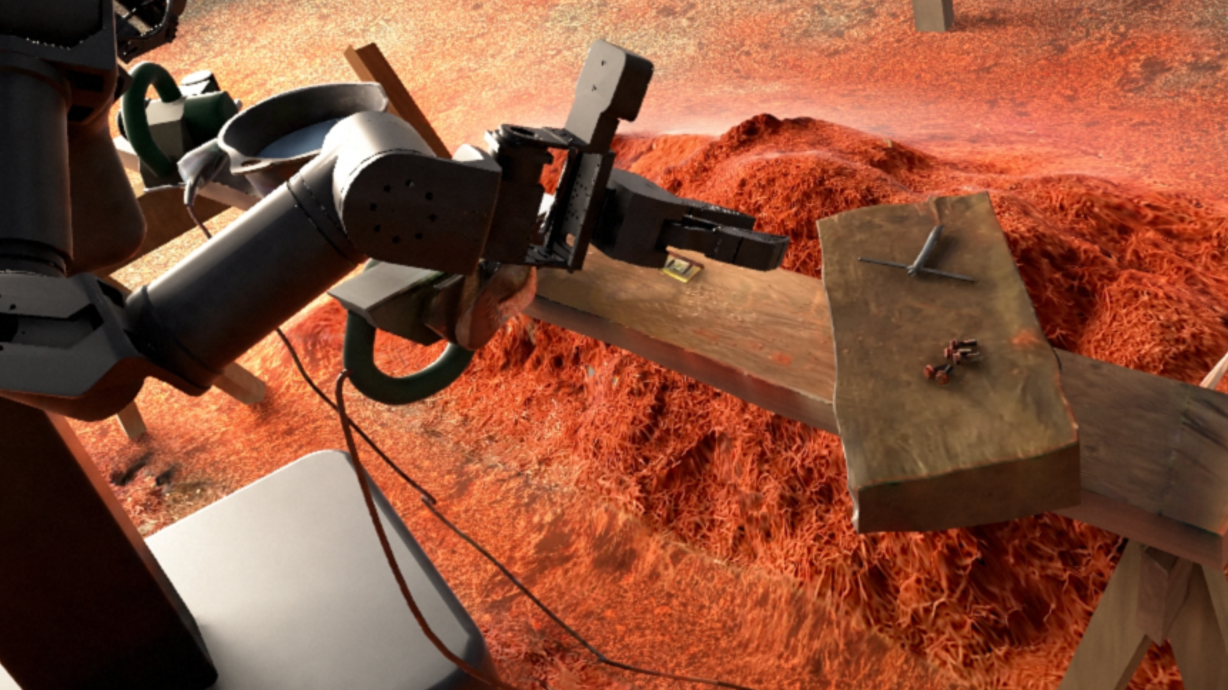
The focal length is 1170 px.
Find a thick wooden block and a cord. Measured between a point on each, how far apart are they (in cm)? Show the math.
Thick wooden block: pixel (939, 462), depth ≈ 91.7 cm
Cord: pixel (402, 582), depth ≈ 126.1 cm
Gap across the image ≈ 53.1 cm
Depth gap = 126.1 - 91.7 = 34.4 cm
Straight-line distance = √(gap across the image² + depth gap²) = √(53.1² + 34.4²) = 63.3 cm
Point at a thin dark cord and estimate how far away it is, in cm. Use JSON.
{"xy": [427, 496], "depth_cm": 168.6}
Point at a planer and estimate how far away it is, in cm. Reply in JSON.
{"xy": [160, 146], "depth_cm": 173.4}
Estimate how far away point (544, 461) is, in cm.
219.7
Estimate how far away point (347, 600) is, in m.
1.560
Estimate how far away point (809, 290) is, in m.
1.245
